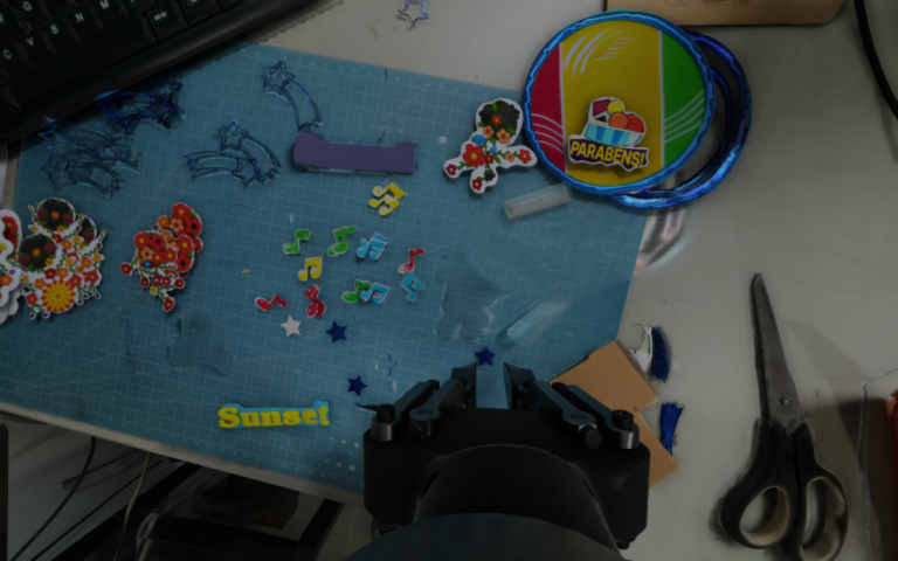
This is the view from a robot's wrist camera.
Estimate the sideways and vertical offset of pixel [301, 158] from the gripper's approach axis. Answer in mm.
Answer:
left 128, up 138
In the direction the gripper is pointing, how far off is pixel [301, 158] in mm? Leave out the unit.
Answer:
11
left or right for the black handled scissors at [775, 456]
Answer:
right
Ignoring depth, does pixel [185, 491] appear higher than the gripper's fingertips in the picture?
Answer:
no
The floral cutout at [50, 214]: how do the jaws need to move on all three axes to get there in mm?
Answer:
left 319, up 102, forward 11
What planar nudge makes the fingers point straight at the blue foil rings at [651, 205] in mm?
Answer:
right 102, up 104
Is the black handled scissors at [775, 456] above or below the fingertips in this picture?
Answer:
below
